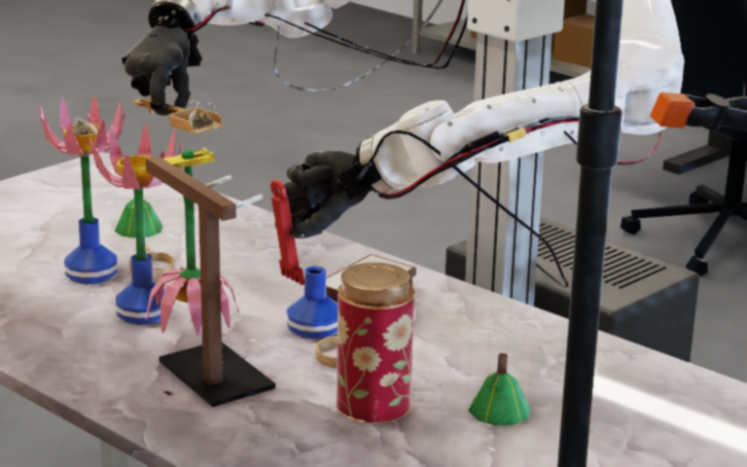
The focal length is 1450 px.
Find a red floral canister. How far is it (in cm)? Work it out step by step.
Pixel: (372, 331)
Endpoints: (337, 352), (412, 353)
Size in the image = √((412 − 337)² + (353 − 352)²) = 75 px
Physical size ≈ 9.9 cm
Depth = focal length × physical size ÷ size in the image = 1450 × 9.9 ÷ 75 = 191.4 cm
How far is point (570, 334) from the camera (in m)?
1.23
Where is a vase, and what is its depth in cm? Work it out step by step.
Pixel: (312, 306)
Endpoints: (311, 266), (311, 338)
Size in the image = 338 − 266 = 72 px
Physical size ≈ 10.8 cm
Depth = focal length × physical size ÷ size in the image = 1450 × 10.8 ÷ 72 = 217.5 cm
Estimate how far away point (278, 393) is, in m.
2.01
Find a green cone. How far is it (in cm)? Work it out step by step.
Pixel: (497, 391)
Endpoints: (469, 405), (519, 384)
Size in the image = √((519 − 469)² + (405 − 384)²) = 54 px
Physical size ≈ 7.4 cm
Depth = focal length × physical size ÷ size in the image = 1450 × 7.4 ÷ 54 = 198.7 cm
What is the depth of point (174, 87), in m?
2.27
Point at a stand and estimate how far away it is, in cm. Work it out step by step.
Pixel: (211, 372)
Endpoints: (202, 147), (219, 405)
Size in the image = √((219 − 202)² + (405 − 147)²) = 259 px
Physical size ≈ 37.1 cm
Depth = focal length × physical size ÷ size in the image = 1450 × 37.1 ÷ 259 = 207.7 cm
